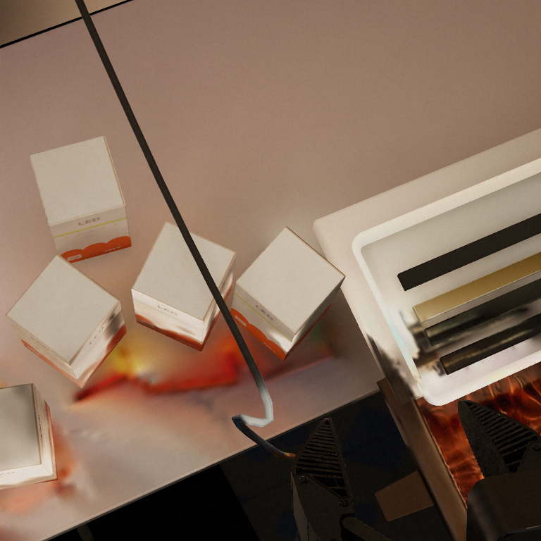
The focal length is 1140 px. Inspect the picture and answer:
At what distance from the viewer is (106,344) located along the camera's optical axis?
29.02 inches

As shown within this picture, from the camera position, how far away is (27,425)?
0.664 m

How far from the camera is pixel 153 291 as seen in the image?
69.2 centimetres

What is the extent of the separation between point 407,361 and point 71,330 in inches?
8.36

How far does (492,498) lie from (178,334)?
39.7 cm

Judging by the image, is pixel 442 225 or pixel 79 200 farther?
pixel 442 225

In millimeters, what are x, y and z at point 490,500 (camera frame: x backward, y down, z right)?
(-381, 77, 74)

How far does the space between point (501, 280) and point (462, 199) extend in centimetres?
6.0

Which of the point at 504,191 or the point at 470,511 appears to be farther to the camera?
the point at 504,191

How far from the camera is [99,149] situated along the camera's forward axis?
715 millimetres

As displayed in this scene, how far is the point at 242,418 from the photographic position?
0.663 meters

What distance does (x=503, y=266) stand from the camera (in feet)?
2.489

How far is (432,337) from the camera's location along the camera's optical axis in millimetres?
737

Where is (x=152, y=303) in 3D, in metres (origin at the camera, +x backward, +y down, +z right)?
(-0.702, 0.021, -0.073)

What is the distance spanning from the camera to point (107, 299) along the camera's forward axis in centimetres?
68.9

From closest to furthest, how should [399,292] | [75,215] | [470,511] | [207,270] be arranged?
[470,511] → [207,270] → [75,215] → [399,292]

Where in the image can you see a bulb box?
[91,183]

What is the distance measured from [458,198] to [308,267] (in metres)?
0.126

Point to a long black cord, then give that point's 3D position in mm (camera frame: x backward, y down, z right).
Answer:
[87, 19], at (-622, -137, -100)

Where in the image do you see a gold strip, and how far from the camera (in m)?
(491, 282), 0.750 m
